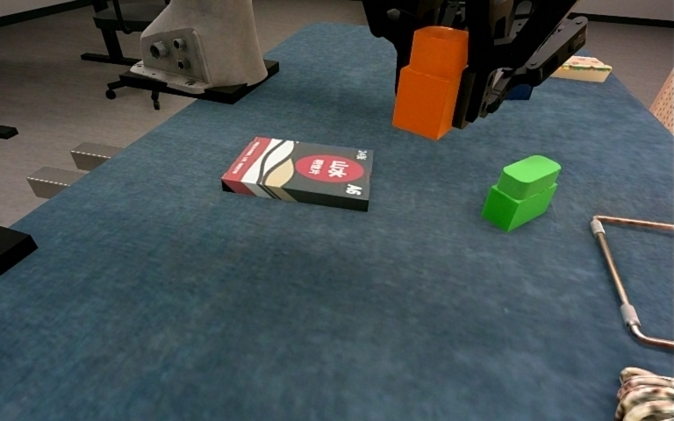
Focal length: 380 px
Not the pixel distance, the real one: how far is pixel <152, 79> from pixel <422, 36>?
about 0.531 m

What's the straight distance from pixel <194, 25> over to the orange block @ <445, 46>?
about 0.463 m

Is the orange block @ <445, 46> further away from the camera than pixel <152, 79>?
no

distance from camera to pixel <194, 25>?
about 0.538 m

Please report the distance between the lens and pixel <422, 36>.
about 0.203 m

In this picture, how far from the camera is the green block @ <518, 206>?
about 0.346 m

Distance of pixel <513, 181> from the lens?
about 0.341 m

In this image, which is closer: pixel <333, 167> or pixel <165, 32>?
pixel <333, 167>

